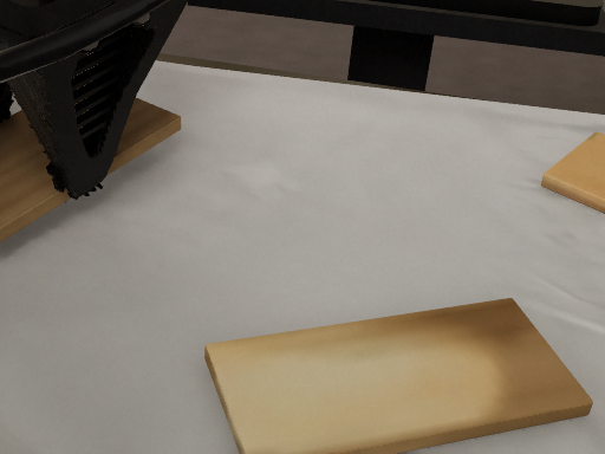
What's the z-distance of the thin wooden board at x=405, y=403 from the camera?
26.2 cm
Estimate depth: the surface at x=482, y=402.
26.5 cm
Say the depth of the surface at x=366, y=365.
27.3 cm
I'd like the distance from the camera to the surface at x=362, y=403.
26.1 cm
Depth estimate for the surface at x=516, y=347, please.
28.6 cm
